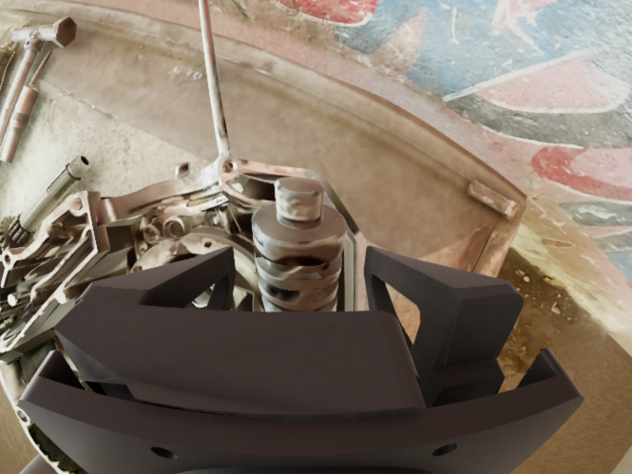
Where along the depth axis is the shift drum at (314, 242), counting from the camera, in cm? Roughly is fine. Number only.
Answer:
11
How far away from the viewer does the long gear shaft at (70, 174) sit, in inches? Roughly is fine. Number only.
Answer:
8
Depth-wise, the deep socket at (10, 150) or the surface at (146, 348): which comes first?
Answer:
surface at (146, 348)
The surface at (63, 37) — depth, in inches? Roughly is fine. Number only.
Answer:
8
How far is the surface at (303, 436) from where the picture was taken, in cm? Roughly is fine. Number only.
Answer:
3
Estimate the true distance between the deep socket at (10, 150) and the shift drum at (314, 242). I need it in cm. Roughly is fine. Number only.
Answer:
34
